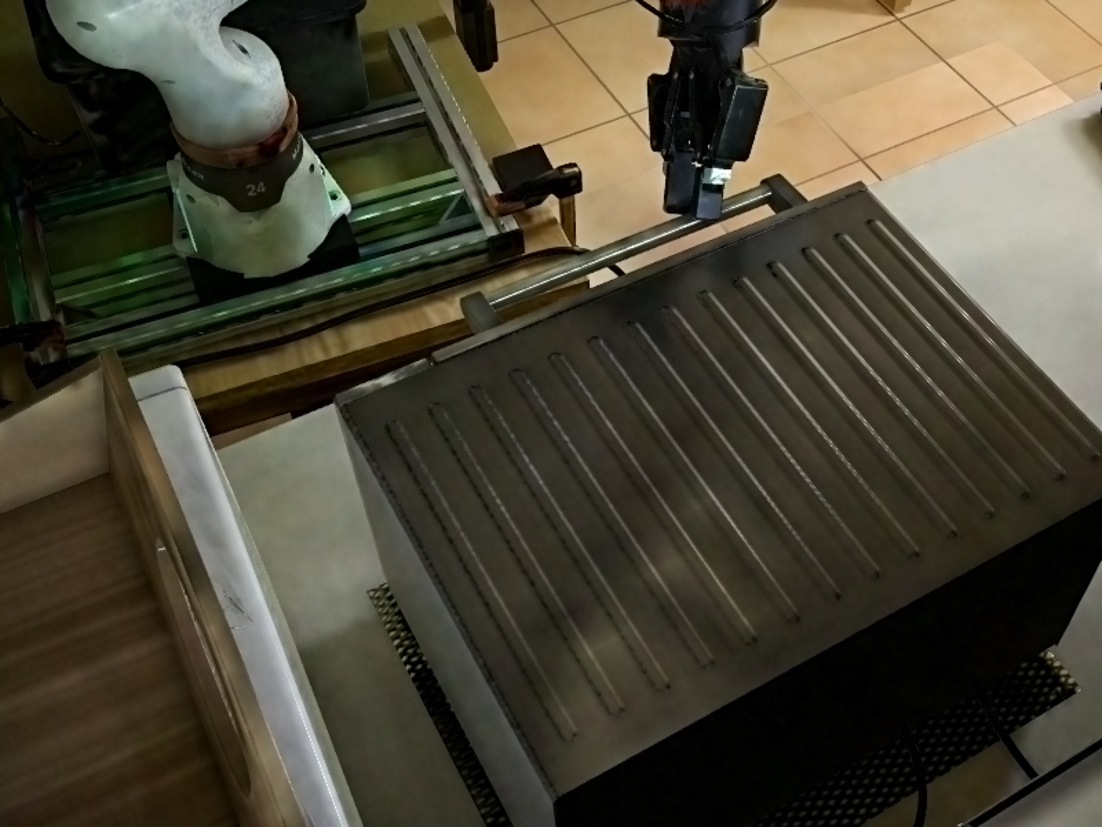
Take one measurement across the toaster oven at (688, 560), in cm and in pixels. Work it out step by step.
Physical size ≈ 53.0 cm
Opposite edges: (407, 671), (1078, 408)
Apparent size = √((1078 − 407)² + (671 − 408)²) = 721 px
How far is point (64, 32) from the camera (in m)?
1.10
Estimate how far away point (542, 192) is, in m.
1.48
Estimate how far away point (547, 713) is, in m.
0.72
